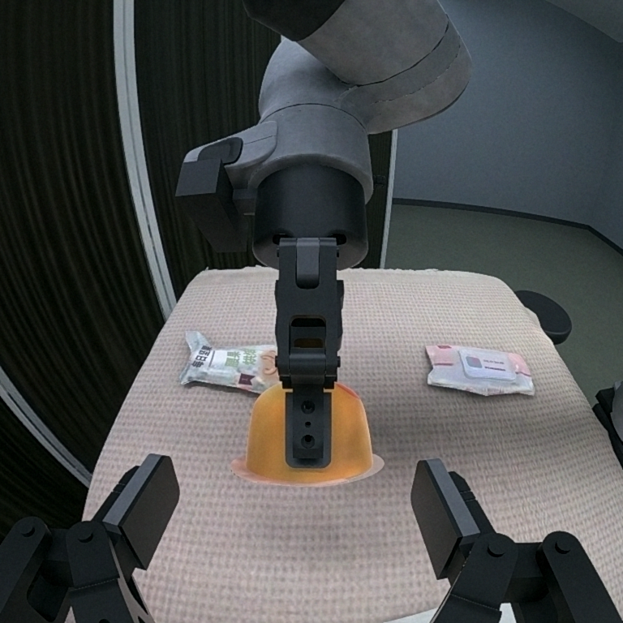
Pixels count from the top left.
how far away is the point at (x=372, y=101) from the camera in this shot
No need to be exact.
The camera is 19 cm from the point at (x=372, y=101).
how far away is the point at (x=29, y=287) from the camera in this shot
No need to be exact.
The camera is 53 cm from the point at (x=29, y=287).
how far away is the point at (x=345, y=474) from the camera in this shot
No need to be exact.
The camera is 15 cm from the point at (x=345, y=474).
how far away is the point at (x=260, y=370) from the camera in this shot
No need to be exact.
The camera is 41 cm from the point at (x=260, y=370).
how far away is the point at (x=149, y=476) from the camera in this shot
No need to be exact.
The camera is 8 cm from the point at (x=149, y=476).
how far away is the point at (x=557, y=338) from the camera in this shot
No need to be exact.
The camera is 78 cm from the point at (x=557, y=338).
